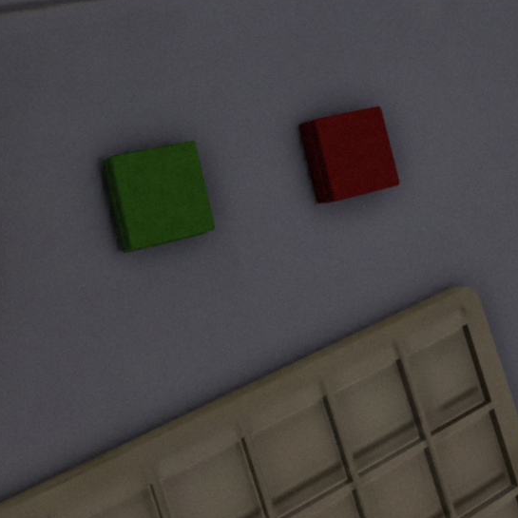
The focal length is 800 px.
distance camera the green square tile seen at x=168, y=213 Around 21.8 centimeters
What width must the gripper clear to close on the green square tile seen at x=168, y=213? Around 2.6 centimeters
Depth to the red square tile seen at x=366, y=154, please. Around 24.7 centimeters
